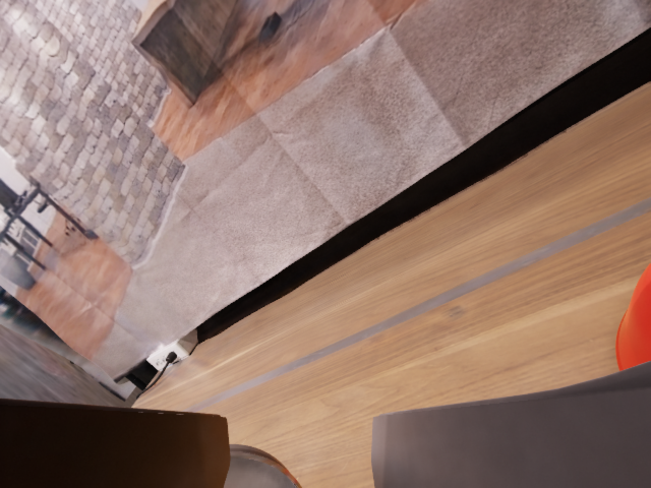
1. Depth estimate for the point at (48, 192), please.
approximately 73.7 cm
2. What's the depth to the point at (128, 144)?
approximately 64.4 cm
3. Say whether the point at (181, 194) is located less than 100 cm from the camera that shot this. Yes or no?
yes
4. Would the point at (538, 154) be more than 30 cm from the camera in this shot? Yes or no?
yes
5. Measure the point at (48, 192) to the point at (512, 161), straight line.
approximately 86.8 cm
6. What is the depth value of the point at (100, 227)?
approximately 75.0 cm
